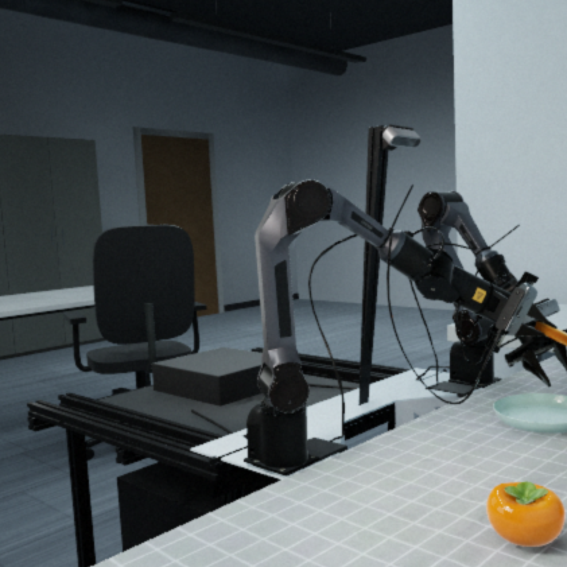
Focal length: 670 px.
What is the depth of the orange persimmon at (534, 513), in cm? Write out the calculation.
Physical size ≈ 8.5 cm
Edges: (487, 513), (565, 513)
Apparent size = 565 − 487 = 78 px
Depth = focal length × physical size / apparent size = 670 × 8.5 / 78 = 73.0 cm
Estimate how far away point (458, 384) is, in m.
1.485
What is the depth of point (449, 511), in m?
0.857
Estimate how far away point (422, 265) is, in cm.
106.2
